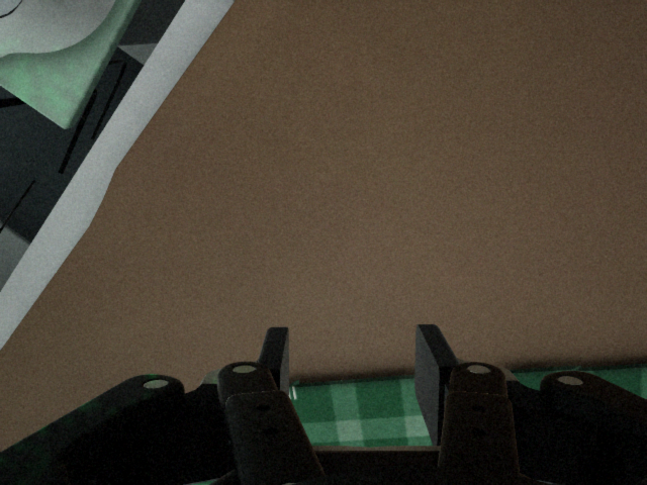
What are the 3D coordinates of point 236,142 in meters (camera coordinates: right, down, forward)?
(-0.046, -0.053, 0.334)

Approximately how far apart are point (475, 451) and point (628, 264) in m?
0.27

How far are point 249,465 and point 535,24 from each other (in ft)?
0.89

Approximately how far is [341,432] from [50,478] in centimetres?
29.5

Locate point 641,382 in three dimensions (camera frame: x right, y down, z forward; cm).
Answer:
(17.4, 7.7, 34.6)

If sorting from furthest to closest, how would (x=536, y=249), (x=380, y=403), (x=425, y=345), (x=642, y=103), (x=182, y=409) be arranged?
1. (x=380, y=403)
2. (x=536, y=249)
3. (x=642, y=103)
4. (x=425, y=345)
5. (x=182, y=409)

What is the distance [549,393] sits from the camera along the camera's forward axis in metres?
0.13

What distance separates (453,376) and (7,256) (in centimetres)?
124.8

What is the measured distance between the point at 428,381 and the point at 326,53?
201mm

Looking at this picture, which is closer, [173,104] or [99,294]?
[173,104]

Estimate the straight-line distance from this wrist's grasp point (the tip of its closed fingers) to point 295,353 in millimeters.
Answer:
187

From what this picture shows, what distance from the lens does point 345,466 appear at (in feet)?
0.34

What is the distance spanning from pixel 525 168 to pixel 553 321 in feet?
0.29

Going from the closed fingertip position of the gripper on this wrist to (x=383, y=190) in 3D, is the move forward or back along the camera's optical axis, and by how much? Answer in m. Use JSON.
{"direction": "forward", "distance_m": 0.145}

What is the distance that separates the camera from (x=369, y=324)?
0.36 meters

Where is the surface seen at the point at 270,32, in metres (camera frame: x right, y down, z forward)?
(-0.026, -0.104, 0.314)

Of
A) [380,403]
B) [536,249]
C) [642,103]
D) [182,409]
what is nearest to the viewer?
[182,409]

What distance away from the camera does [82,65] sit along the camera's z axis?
0.46m

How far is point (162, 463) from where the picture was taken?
0.431 ft

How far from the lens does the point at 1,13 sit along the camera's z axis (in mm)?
332

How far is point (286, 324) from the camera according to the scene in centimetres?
36.5

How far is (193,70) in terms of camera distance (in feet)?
1.05

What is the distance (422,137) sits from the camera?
32.2 cm

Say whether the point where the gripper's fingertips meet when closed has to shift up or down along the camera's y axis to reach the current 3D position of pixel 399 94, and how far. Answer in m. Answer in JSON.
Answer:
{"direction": "up", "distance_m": 0.108}

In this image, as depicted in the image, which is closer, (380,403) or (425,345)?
(425,345)

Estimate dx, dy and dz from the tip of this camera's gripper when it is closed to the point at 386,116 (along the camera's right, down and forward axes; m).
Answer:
(0.024, -0.098, 0.133)
